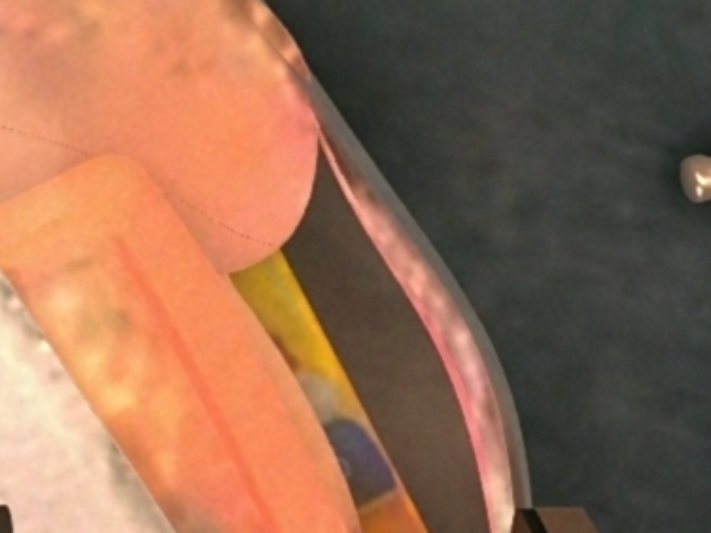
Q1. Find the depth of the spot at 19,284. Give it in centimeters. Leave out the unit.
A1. 18.2

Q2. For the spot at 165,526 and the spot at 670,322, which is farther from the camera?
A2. spot at 670,322

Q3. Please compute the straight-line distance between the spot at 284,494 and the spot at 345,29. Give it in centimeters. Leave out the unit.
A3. 9.4

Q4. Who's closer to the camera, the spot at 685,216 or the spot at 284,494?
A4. spot at 284,494

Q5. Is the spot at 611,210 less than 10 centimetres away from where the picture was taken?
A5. nope

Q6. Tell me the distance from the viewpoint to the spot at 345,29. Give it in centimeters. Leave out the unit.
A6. 25.9

